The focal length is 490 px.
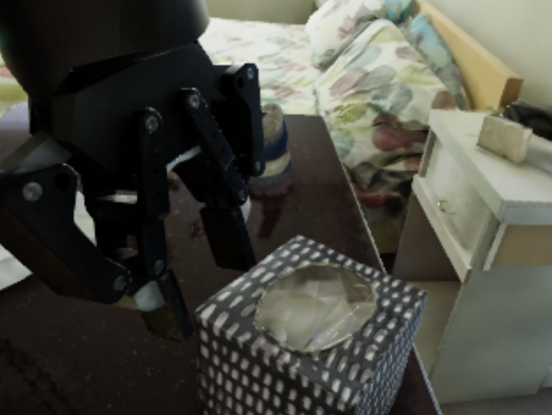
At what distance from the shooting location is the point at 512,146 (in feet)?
3.280

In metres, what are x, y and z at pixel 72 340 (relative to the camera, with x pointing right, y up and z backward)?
(-0.167, -0.112, -0.460)

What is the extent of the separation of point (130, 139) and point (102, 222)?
0.039 m

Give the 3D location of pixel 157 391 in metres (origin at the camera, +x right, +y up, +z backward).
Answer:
(-0.089, -0.146, -0.420)

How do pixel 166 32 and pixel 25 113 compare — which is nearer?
pixel 166 32

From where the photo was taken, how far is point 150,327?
238 mm

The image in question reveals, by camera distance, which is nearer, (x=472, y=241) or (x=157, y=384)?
(x=157, y=384)

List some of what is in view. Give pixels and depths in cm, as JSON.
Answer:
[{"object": "box", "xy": [278, 326], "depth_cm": 30.6}]

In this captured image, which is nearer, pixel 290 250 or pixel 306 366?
pixel 306 366

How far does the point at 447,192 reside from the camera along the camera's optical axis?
1174mm

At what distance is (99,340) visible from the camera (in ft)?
1.511

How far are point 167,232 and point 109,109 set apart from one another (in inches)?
16.09

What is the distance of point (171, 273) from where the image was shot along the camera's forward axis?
0.219 meters

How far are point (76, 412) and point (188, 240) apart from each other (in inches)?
8.44

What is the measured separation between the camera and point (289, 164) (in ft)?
2.225

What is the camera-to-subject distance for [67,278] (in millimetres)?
185

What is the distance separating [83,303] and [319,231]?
259 mm

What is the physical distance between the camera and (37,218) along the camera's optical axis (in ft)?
0.542
